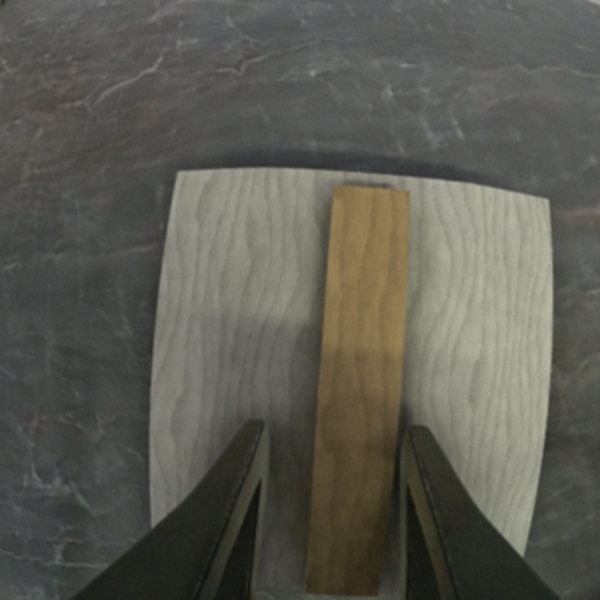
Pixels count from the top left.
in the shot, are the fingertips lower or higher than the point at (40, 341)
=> The fingertips are lower in the shot.
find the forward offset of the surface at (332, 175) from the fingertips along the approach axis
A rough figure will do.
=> 5 centimetres in the pointing direction.
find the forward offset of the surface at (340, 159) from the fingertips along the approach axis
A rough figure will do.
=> 9 centimetres in the pointing direction.
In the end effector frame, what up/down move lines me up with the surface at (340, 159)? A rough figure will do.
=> Target offset 5 centimetres up.
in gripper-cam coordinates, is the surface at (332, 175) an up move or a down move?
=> Nudge it up.
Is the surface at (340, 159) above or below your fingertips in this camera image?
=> In the camera image, the surface at (340, 159) is above the fingertips.
